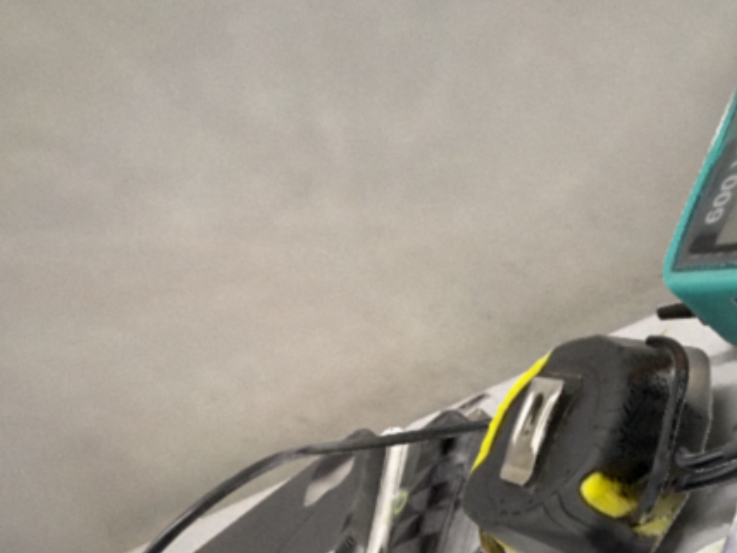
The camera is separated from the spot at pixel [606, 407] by 41.4cm.
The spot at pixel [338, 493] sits 53.7cm from the camera.
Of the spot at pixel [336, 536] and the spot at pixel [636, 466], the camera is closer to the spot at pixel [636, 466].
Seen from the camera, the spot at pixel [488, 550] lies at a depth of 46.5cm.
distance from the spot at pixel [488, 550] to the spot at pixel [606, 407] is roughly 7.9cm
